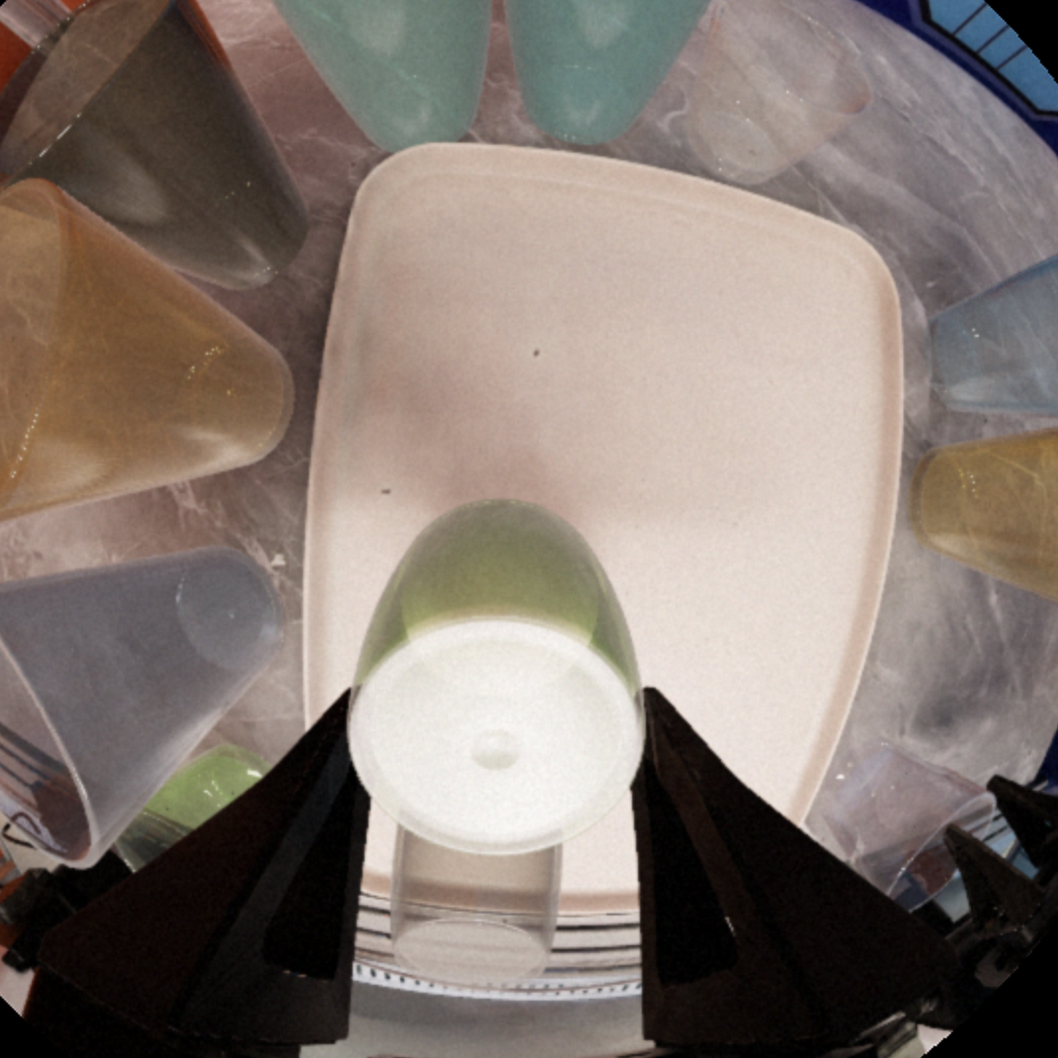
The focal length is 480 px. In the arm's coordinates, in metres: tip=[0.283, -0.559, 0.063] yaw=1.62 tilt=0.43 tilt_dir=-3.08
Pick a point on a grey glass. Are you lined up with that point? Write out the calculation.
Grey glass: pixel (185, 151)
Going straight down, the gripper lands at: (501, 590)
Gap right in the picture: about -0.088 m
Gap up in the picture: about 0.144 m
Picture right, in the arm's axes = (cos(yaw), sin(yaw)) = (cos(1.62), sin(1.62)) = (-0.049, 0.999)
Picture up, in the arm's axes = (-sin(yaw), cos(yaw)) = (-0.999, -0.049)
Move = gap right * picture right + gap up * picture up = -0.088 * (-0.049, 0.999) + 0.144 * (-0.999, -0.049) = (-0.140, -0.095) m
Target = tip + move = (0.283, -0.559) + (-0.140, -0.095) = (0.143, -0.654) m
Length of the move = sqrt((-0.140)^2 + (-0.095)^2) = 0.169 m
Lined up (within 0.02 m)? 0.169 >= 0.02, so no
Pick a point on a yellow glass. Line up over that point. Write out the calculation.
Yellow glass: pixel (119, 407)
Going straight down, the gripper lands at: (501, 590)
Gap right in the picture: about -0.084 m
Gap up in the picture: about 0.066 m
Picture right, in the arm's axes = (cos(yaw), sin(yaw)) = (cos(1.62), sin(1.62)) = (-0.049, 0.999)
Picture up, in the arm's axes = (-sin(yaw), cos(yaw)) = (-0.999, -0.049)
Move = gap right * picture right + gap up * picture up = -0.084 * (-0.049, 0.999) + 0.066 * (-0.999, -0.049) = (-0.062, -0.087) m
Target = tip + move = (0.283, -0.559) + (-0.062, -0.087) = (0.221, -0.646) m
Length of the move = sqrt((-0.062)^2 + (-0.087)^2) = 0.107 m
Lined up before moving (within 0.02 m)? 0.107 >= 0.02, so no
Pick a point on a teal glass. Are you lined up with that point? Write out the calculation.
Teal glass: pixel (597, 50)
Going straight down, the gripper lands at: (501, 590)
Gap right in the picture: about 0.034 m
Gap up in the picture: about 0.198 m
Picture right, in the arm's axes = (cos(yaw), sin(yaw)) = (cos(1.62), sin(1.62)) = (-0.049, 0.999)
Picture up, in the arm's axes = (-sin(yaw), cos(yaw)) = (-0.999, -0.049)
Move = gap right * picture right + gap up * picture up = 0.034 * (-0.049, 0.999) + 0.198 * (-0.999, -0.049) = (-0.199, 0.024) m
Target = tip + move = (0.283, -0.559) + (-0.199, 0.024) = (0.084, -0.535) m
Length of the move = sqrt((-0.199)^2 + 0.024^2) = 0.200 m
Lined up (within 0.02 m)? 0.200 >= 0.02, so no
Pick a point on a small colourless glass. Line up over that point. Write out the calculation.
Small colourless glass: pixel (785, 70)
Going straight down, the gripper lands at: (501, 590)
Gap right in the picture: about 0.137 m
Gap up in the picture: about 0.248 m
Picture right, in the arm's axes = (cos(yaw), sin(yaw)) = (cos(1.62), sin(1.62)) = (-0.049, 0.999)
Picture up, in the arm's axes = (-sin(yaw), cos(yaw)) = (-0.999, -0.049)
Move = gap right * picture right + gap up * picture up = 0.137 * (-0.049, 0.999) + 0.248 * (-0.999, -0.049) = (-0.254, 0.125) m
Target = tip + move = (0.283, -0.559) + (-0.254, 0.125) = (0.029, -0.434) m
Length of the move = sqrt((-0.254)^2 + 0.125^2) = 0.283 m
Lined up before moving (within 0.02 m)? 0.283 >= 0.02, so no
